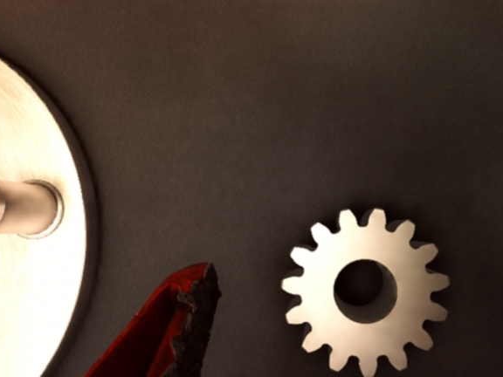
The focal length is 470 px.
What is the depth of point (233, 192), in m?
0.147
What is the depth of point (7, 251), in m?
0.141
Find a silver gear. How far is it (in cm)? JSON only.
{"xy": [372, 325], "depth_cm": 11.7}
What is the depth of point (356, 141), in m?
0.147
